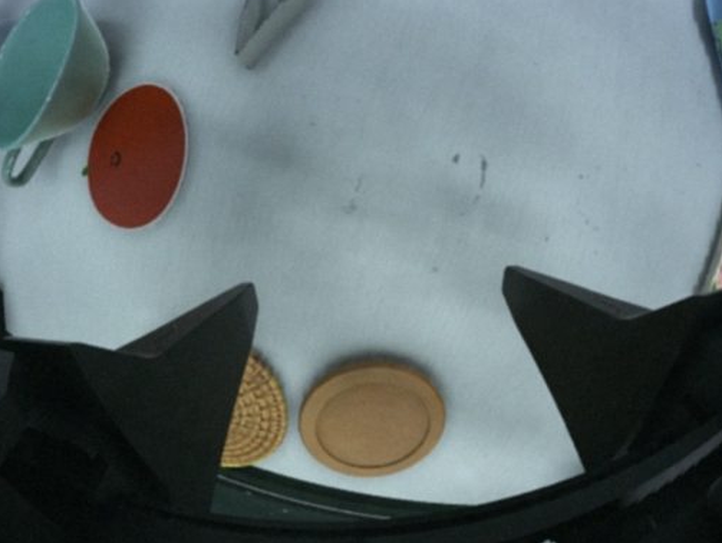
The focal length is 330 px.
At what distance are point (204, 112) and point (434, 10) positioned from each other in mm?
141

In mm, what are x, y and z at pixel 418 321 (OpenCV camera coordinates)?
(32, 28, 179)

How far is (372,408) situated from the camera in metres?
0.18

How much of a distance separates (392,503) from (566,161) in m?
0.29

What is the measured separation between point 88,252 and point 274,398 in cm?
15.5

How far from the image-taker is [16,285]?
0.16 m

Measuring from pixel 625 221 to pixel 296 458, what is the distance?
27.9 centimetres

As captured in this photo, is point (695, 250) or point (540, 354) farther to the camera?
point (695, 250)

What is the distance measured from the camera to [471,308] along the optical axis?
17.9 cm

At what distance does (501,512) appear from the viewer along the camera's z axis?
0.04 meters

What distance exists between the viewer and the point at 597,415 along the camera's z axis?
62 mm

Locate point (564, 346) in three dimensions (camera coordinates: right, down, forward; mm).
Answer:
(56, 21, 76)

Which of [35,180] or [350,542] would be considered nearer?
[350,542]

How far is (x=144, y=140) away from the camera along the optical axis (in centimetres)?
14.8

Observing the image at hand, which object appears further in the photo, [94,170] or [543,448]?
[543,448]

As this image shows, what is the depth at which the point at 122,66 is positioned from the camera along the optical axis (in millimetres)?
138

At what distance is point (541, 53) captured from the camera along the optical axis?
14.8cm
